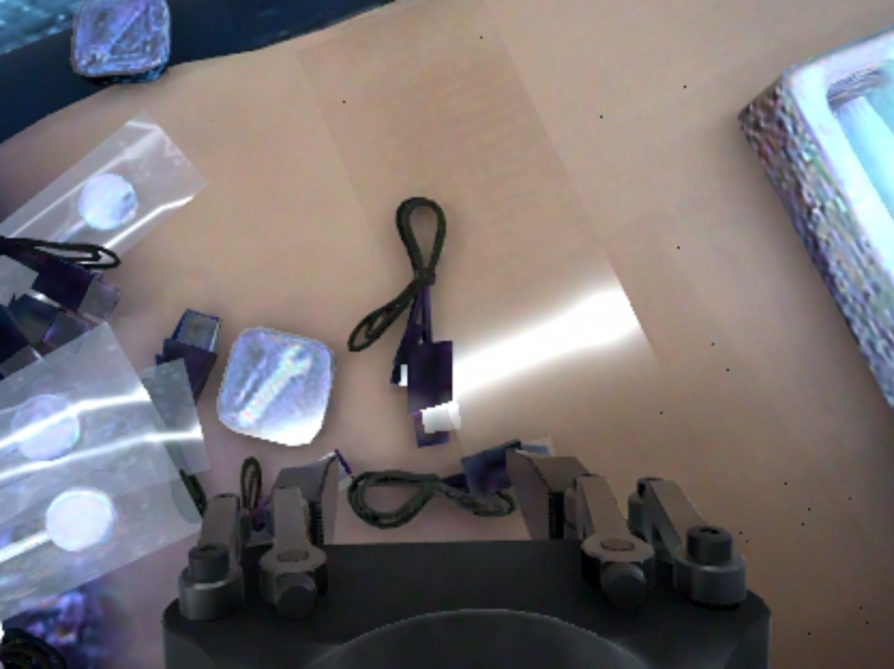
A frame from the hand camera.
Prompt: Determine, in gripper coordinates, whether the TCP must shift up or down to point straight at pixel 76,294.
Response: up

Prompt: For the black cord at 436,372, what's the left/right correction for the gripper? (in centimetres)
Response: right: 0.7

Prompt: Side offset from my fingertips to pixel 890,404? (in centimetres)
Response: right: 17.3

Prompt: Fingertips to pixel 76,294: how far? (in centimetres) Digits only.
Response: 14.0

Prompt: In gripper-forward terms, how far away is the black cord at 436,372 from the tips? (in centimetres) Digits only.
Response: 4.2

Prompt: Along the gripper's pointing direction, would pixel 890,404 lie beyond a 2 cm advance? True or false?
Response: True.

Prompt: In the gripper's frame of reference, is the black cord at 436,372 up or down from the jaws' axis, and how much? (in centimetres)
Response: up: 2.1

